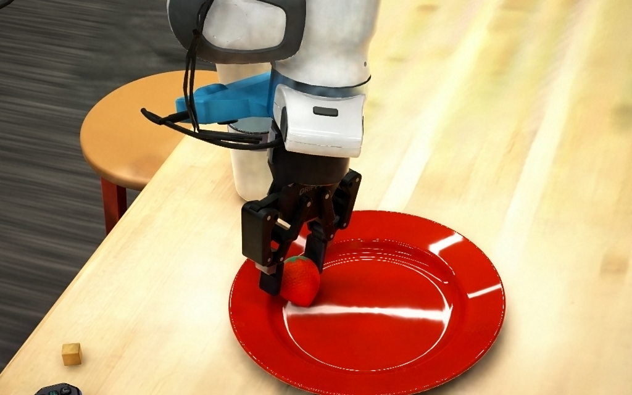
For this image, determine the depth of the surface at (361,253). (in metres) Digits only.
Answer:
1.168
Checking: how far is the surface at (186,270) from my camera right now (metres)? Digits only.
Answer:
1.168
What is the true 3D distance from the small toy strawberry at pixel (299,268) to the surface at (186,270) (metres)? Digits only.
Answer:
0.136
